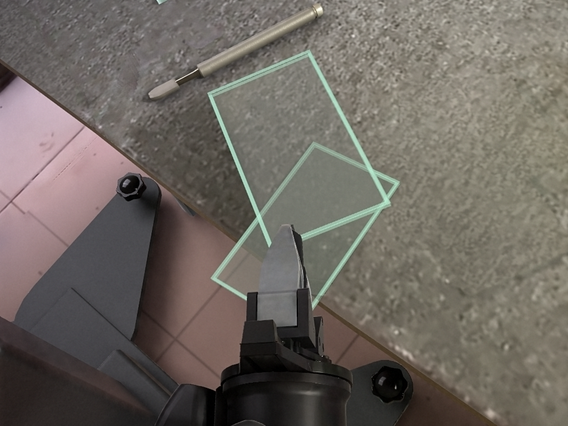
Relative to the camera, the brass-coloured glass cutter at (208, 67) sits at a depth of 62.6 cm.
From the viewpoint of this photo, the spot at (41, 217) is 155.3 cm away.
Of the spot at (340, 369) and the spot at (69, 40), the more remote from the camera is the spot at (69, 40).
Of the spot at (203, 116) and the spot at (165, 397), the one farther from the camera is the spot at (165, 397).
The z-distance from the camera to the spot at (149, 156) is 60.6 cm.
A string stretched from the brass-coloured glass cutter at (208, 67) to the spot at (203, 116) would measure 5.0 cm.
